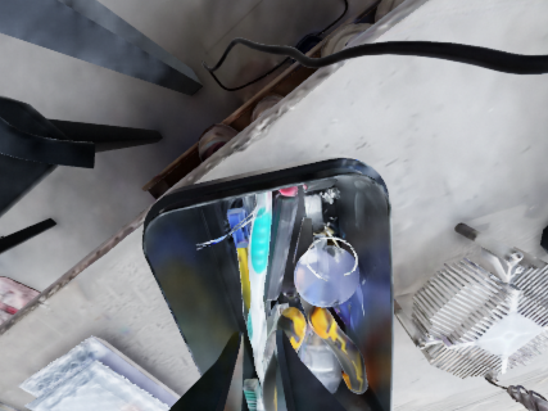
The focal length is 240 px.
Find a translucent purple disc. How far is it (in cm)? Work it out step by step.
Location: (316, 283)
Edges: (326, 236), (326, 306)
Span in pixels = 306 - 236 = 70 px
Real span ~ 4.4 cm
Depth = focal length * real span / span in pixels = 240 * 4.4 / 70 = 15.1 cm
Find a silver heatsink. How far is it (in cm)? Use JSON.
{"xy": [507, 280], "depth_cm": 13.6}
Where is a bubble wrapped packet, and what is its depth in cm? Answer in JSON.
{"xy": [107, 403], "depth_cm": 19.2}
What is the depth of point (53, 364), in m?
0.19
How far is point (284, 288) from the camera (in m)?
0.17
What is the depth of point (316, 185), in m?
0.14
